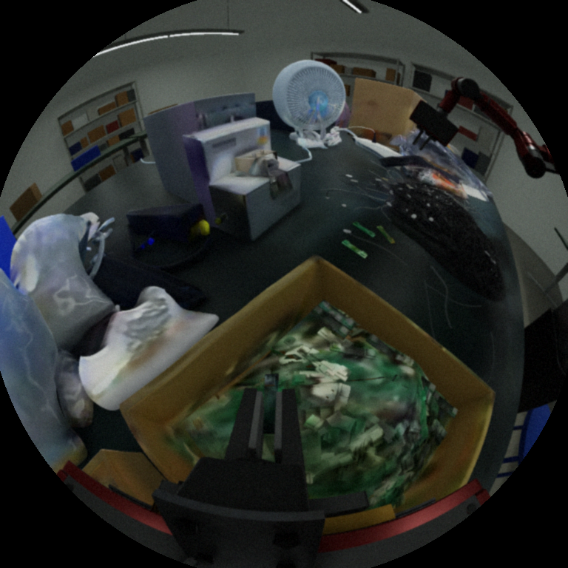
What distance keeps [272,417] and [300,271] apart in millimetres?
107

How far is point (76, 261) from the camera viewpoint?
7.23 inches

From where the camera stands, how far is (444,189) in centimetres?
42.8

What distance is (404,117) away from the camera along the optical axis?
514mm

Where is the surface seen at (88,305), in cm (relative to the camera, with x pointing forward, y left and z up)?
(17.5, 25.0, -2.8)

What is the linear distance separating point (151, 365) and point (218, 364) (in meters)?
0.084

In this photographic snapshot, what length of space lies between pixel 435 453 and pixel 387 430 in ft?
0.315

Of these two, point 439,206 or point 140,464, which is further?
point 439,206

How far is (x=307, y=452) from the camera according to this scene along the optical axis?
0.306ft

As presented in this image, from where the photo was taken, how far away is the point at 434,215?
0.314 meters

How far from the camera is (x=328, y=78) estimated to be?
0.401 meters

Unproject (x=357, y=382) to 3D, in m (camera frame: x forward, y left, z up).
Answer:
(0.126, -0.052, -0.069)

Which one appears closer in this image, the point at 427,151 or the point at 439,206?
the point at 439,206

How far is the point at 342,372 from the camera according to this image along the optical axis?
12.9cm

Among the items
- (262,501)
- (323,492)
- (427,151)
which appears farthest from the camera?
(427,151)

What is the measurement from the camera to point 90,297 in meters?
0.179

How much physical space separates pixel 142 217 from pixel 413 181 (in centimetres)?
63.1
